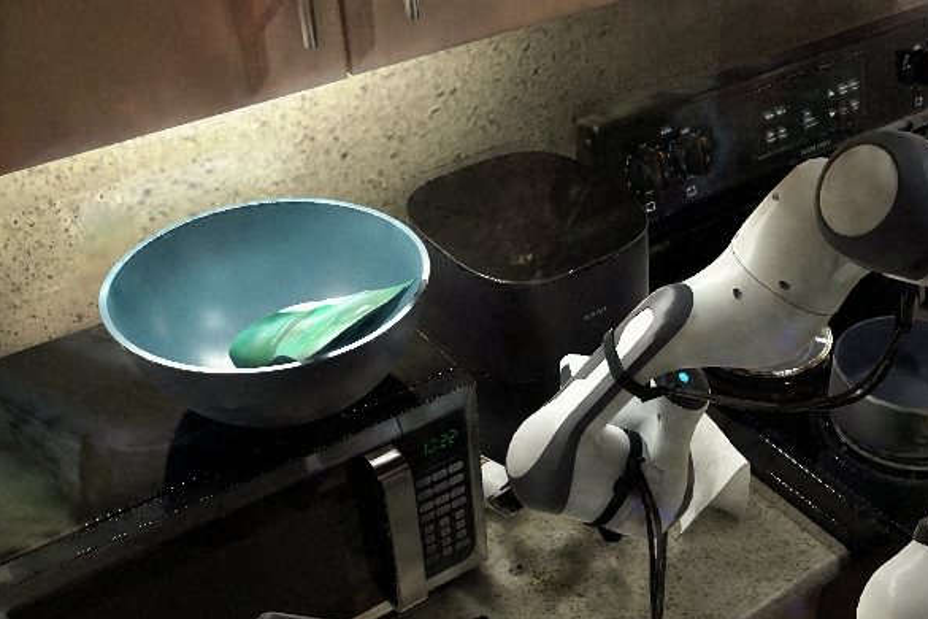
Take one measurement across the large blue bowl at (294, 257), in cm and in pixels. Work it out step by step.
Real span ≈ 28.4 cm
Opposite edges: (100, 313), (420, 313)
Span in pixels = 420 − 100 = 320 px
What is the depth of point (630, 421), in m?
1.142
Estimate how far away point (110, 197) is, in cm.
123.7
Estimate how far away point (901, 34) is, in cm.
176.7
